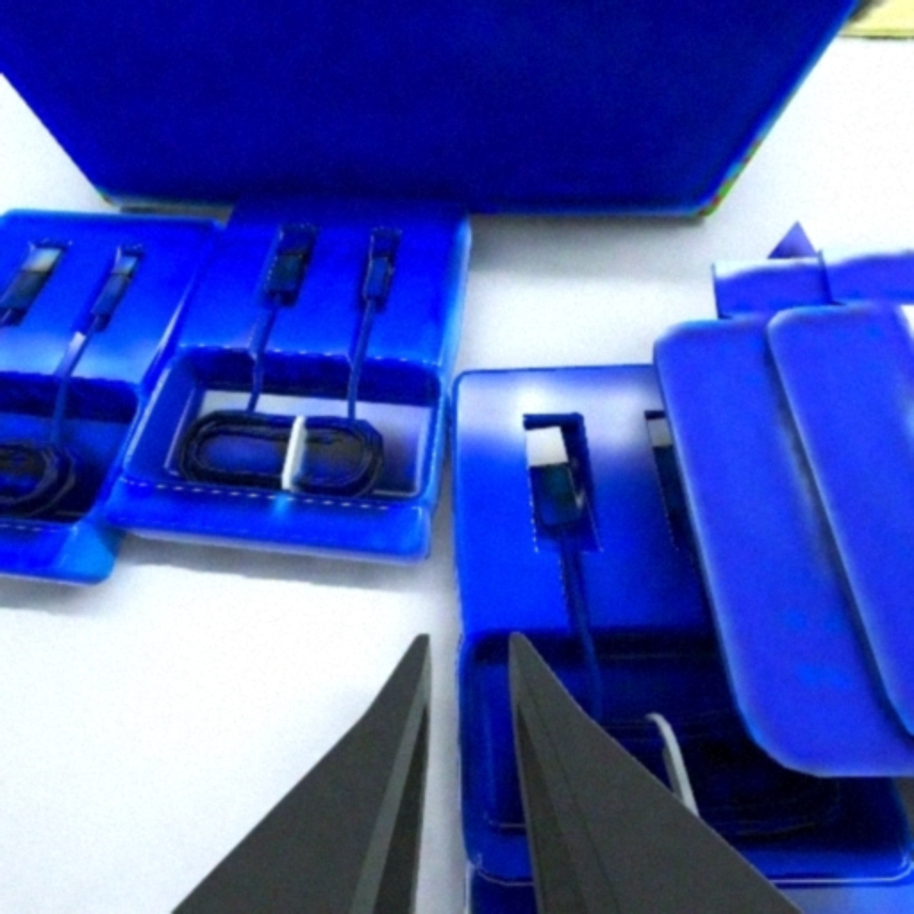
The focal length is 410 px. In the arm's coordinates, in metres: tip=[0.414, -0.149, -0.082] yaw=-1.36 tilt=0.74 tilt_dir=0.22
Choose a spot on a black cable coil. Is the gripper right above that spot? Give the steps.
Black cable coil: at (348, 456)
Where the gripper would land: (469, 651)
Error right in the image ≈ -0.038 m
Error up in the image ≈ 0.058 m
Image right, in the arm's axes = (cos(yaw), sin(yaw)) = (cos(-1.36), sin(-1.36)) = (0.209, -0.978)
Image up, in the arm's axes = (-sin(yaw), cos(yaw)) = (0.978, 0.209)
Move = error right * image right + error up * image up = -0.038 * (0.209, -0.978) + 0.058 * (0.978, 0.209) = (0.049, 0.049) m
Goal = tip + move = (0.414, -0.149) + (0.049, 0.049) = (0.463, -0.100) m
Distance to move = sqrt(0.049^2 + 0.049^2) = 0.069 m
Lined up (within 0.02 m)? 0.069 >= 0.02, so no
